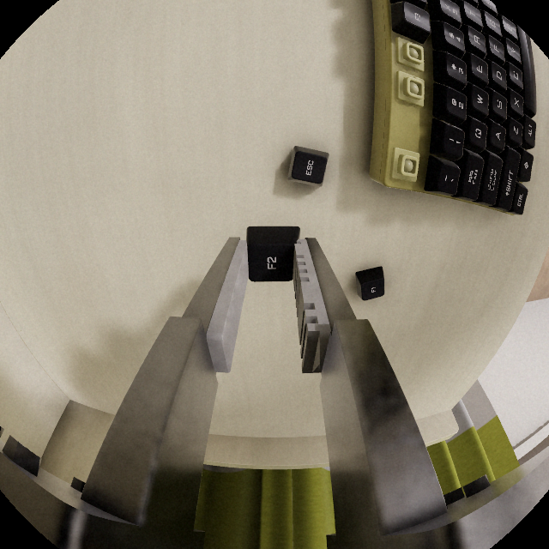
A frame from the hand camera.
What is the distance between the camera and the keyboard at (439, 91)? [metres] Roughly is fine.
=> 0.07 meters.
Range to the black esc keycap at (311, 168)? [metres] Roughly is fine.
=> Its depth is about 0.10 meters.
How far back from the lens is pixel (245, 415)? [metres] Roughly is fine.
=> About 0.23 meters.
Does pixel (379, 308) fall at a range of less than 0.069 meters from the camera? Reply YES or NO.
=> NO
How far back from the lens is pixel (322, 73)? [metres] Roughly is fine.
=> 0.09 meters or so.
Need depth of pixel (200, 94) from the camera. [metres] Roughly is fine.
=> 0.09 meters from the camera.
